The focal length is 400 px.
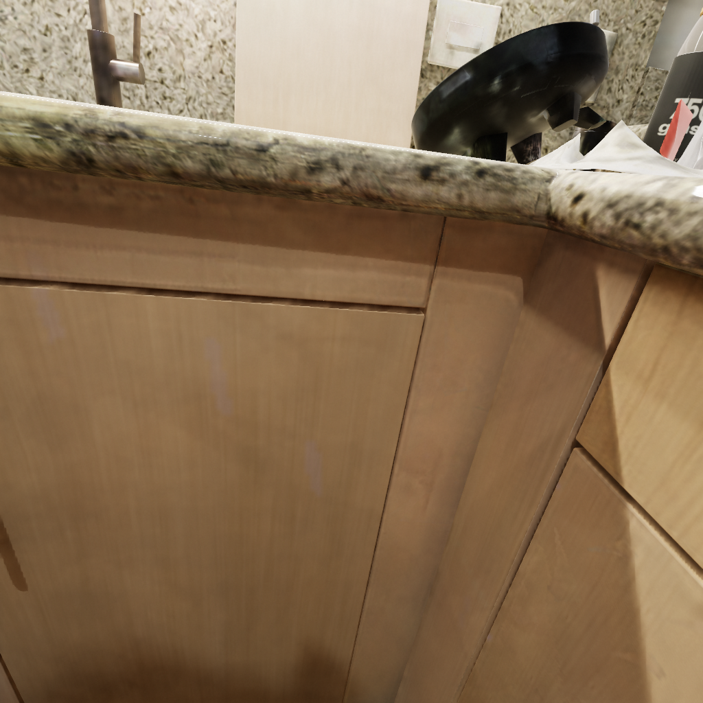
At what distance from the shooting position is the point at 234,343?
303 millimetres

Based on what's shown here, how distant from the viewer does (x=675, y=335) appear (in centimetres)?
19.4

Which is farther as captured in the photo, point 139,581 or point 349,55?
point 349,55

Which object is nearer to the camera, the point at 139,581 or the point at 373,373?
the point at 373,373

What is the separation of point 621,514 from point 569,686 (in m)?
0.127

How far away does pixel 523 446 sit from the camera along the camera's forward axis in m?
0.311

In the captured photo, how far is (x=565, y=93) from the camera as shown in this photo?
1.500 feet

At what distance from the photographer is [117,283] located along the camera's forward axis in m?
0.275

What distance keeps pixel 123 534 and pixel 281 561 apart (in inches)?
6.21

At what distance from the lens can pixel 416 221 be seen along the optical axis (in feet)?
0.920

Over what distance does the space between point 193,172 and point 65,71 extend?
70.5 cm

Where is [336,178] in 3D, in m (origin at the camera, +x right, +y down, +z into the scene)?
(-0.009, -0.104, 0.239)

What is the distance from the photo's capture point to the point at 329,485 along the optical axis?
0.381 meters

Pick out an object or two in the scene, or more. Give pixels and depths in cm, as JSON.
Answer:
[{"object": "round black cookware", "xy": [556, 88], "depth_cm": 44.4}]

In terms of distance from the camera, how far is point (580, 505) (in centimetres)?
25.0

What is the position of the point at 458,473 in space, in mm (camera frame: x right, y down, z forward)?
(108, 123, 398)

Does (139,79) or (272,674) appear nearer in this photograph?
(272,674)

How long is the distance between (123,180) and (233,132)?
0.262ft
